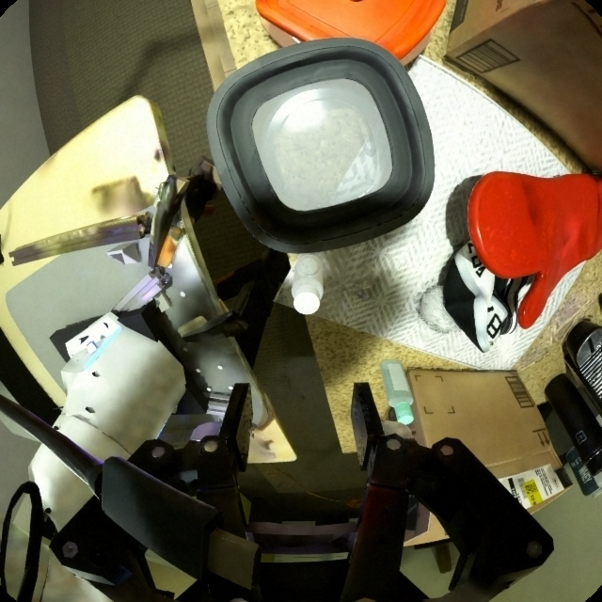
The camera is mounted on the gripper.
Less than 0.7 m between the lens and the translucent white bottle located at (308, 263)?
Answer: yes
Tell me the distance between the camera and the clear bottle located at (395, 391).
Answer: 0.378 m
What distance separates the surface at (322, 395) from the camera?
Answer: 1.749 m
